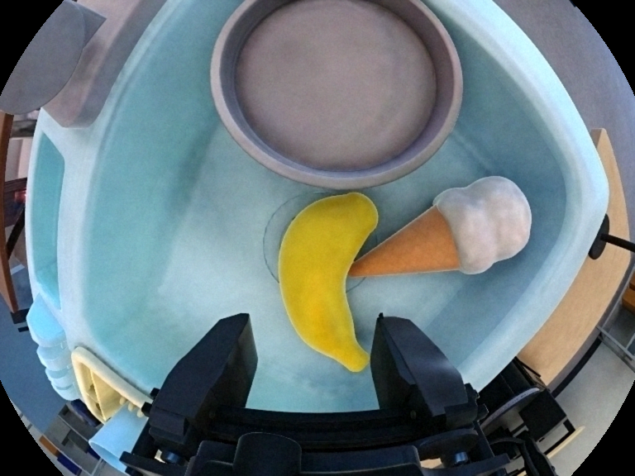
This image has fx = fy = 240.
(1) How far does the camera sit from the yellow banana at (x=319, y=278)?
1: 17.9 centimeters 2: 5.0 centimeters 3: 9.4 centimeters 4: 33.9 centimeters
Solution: 3
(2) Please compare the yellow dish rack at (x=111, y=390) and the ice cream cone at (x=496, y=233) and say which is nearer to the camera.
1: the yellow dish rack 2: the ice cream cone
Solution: 2
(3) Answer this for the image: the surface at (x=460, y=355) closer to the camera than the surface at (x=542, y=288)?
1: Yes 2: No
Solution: 2
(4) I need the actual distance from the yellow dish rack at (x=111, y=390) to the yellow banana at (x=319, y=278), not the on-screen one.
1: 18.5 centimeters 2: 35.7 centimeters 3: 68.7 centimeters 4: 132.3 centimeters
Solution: 1
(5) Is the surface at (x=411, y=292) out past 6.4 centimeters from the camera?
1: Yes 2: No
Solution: 1
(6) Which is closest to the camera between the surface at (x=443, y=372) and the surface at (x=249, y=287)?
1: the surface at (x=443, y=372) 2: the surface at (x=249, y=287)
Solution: 1
